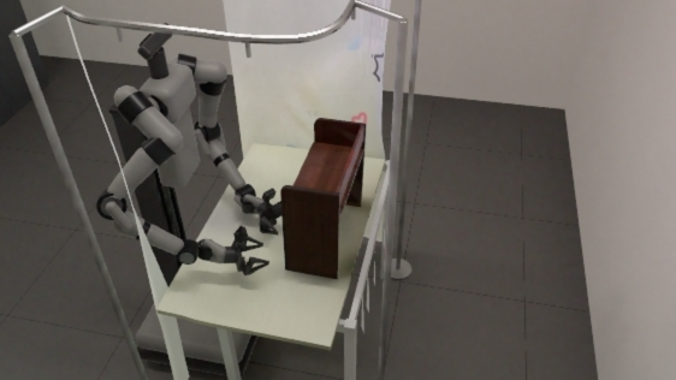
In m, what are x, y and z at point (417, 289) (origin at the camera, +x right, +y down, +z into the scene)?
(0.393, 0.488, 2.989)

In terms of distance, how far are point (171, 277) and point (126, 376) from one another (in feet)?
1.653

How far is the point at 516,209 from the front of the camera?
342.5 cm

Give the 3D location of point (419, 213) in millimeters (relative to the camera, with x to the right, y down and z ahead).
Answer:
(456, 132, 3410)

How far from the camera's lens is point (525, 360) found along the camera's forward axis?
267.5 cm

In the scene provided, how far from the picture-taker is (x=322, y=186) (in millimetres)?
2007

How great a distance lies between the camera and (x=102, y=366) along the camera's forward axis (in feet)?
8.762

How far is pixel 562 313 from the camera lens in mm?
2869

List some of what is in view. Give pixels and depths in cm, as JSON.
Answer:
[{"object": "reddish-brown wooden desk shelf", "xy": [339, 146], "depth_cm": 217.9}]

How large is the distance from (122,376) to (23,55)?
5.826 ft

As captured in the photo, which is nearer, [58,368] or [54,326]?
[58,368]

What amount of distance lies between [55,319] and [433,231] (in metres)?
1.943

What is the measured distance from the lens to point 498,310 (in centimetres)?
288.3

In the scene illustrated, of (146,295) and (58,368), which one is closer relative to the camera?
(58,368)

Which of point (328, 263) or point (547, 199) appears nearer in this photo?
point (328, 263)

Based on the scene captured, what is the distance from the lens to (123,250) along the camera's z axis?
3.209 meters

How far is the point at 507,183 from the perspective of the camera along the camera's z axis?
3.604m

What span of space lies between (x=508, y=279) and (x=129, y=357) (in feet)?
6.013
